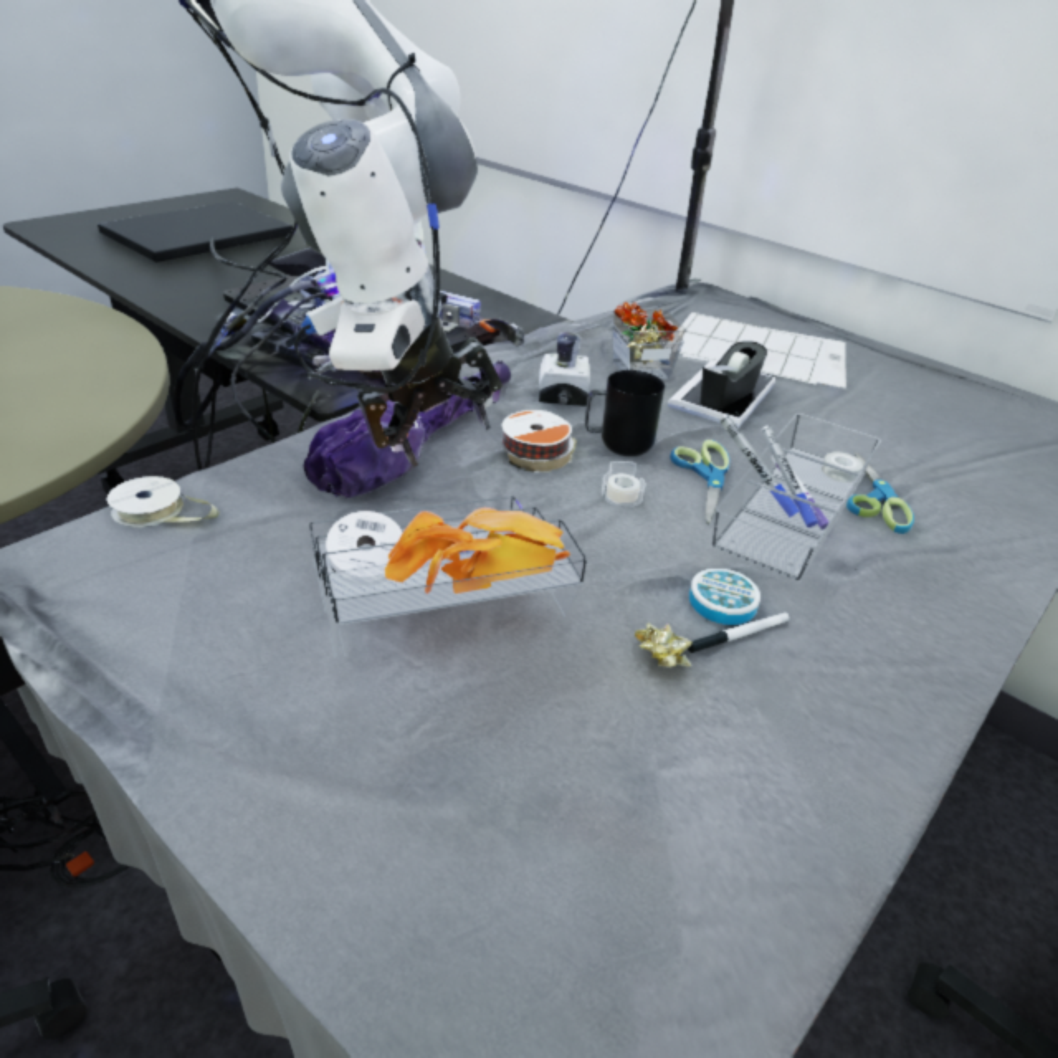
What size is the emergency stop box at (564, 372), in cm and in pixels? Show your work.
Actual span ≈ 11.2 cm
Edges: (564, 332), (564, 405)
Span in the image = 405 - 332 = 73 px
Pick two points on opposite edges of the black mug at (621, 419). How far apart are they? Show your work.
Actual span ≈ 12.5 cm
Edges: (615, 454), (630, 370)
Span in the image = √((630 - 615)² + (454 - 370)²) = 85 px
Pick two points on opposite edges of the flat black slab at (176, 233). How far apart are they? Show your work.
Actual span ≈ 34.8 cm
Edges: (120, 243), (275, 218)
Span in the image = √((275 - 120)² + (243 - 218)²) = 157 px
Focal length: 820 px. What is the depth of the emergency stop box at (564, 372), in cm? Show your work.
Depth = focal length × actual span / span in the image = 820 × 11.2 / 73 = 125.8 cm
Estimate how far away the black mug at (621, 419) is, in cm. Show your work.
Depth = focal length × actual span / span in the image = 820 × 12.5 / 85 = 120.6 cm
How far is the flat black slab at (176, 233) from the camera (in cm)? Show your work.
Depth = focal length × actual span / span in the image = 820 × 34.8 / 157 = 181.8 cm
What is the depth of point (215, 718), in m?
0.760
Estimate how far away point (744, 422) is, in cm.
131.9
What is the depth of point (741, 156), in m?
1.683
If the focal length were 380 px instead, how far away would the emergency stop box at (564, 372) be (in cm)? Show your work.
Depth = focal length × actual span / span in the image = 380 × 11.2 / 73 = 58.3 cm
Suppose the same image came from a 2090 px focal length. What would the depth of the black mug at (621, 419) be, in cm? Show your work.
Depth = focal length × actual span / span in the image = 2090 × 12.5 / 85 = 307.4 cm
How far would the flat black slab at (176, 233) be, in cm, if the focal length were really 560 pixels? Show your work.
Depth = focal length × actual span / span in the image = 560 × 34.8 / 157 = 124.1 cm
